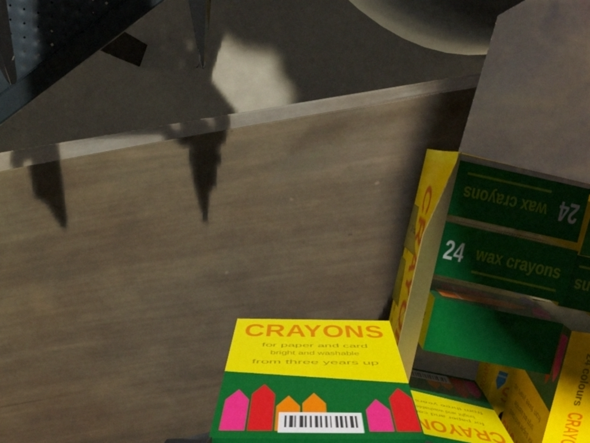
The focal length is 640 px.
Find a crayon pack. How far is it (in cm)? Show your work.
Location: (567, 208)
Opposite edges: (453, 187), (584, 216)
Apparent span = √((584 - 453)² + (216 - 187)²) = 134 px
Physical span ≈ 6.8 cm
Depth = focal length × physical span / apparent span = 640 × 6.8 / 134 = 32.5 cm
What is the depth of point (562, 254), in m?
0.323
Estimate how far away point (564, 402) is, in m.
0.334
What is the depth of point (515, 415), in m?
0.383
